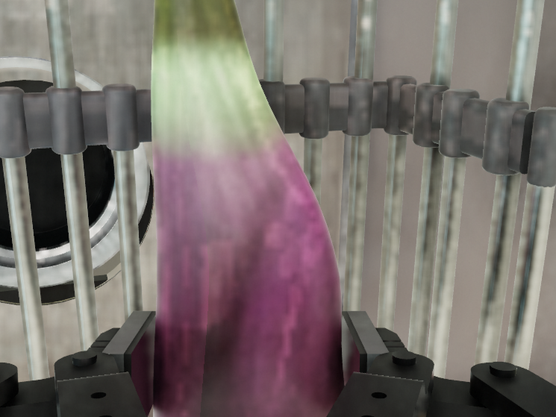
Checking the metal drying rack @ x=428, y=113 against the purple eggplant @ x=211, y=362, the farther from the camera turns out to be the metal drying rack.
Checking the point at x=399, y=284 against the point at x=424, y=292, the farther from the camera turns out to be the point at x=399, y=284.
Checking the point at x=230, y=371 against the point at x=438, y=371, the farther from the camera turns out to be the point at x=438, y=371.
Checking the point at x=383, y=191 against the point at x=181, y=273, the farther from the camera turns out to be the point at x=383, y=191.
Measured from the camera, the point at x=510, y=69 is 0.144 m away.
